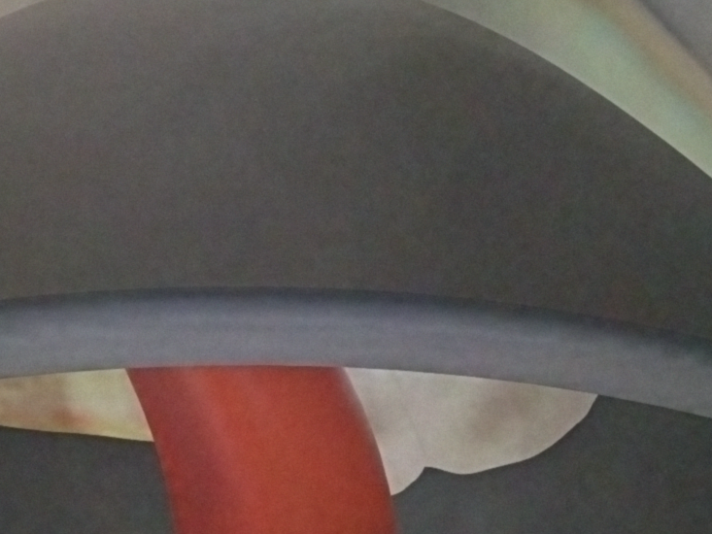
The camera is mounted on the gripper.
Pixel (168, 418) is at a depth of 81 mm.
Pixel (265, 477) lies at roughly 81 mm from the camera.
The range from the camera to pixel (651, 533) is 131 mm.
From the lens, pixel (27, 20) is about 77 mm away.
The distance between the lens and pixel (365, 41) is 67 mm.
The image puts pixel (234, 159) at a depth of 45 mm.
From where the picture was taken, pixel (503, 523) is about 153 mm away.
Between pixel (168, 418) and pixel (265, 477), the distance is 9 mm.
